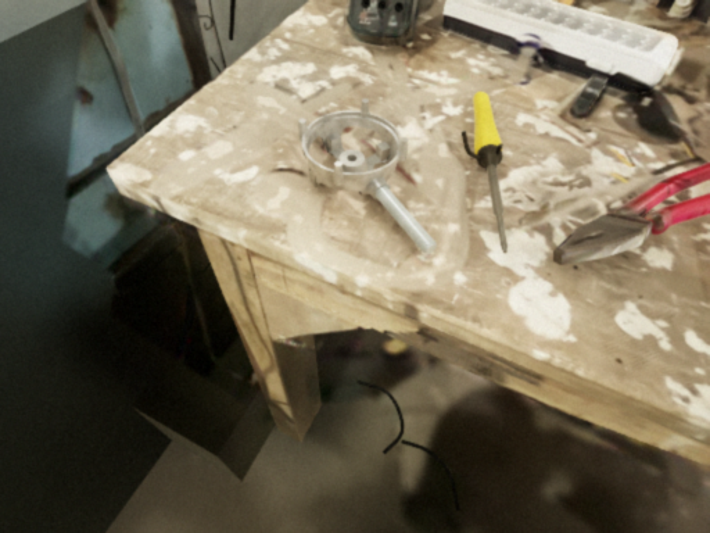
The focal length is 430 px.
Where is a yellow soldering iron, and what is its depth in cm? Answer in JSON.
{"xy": [491, 143], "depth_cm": 37.3}
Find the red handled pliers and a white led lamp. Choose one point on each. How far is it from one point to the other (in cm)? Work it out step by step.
Red handled pliers: at (606, 235), depth: about 31.0 cm
White led lamp: at (484, 20), depth: about 49.5 cm
Gap in the image plane: about 26.2 cm
Depth gap = 49.5 - 31.0 = 18.5 cm
Distance = sqrt(gap in the image plane^2 + depth gap^2) = sqrt(26.2^2 + 18.5^2) = 32.1 cm
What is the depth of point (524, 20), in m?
0.479
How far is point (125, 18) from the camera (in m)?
0.453
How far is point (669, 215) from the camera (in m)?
0.313
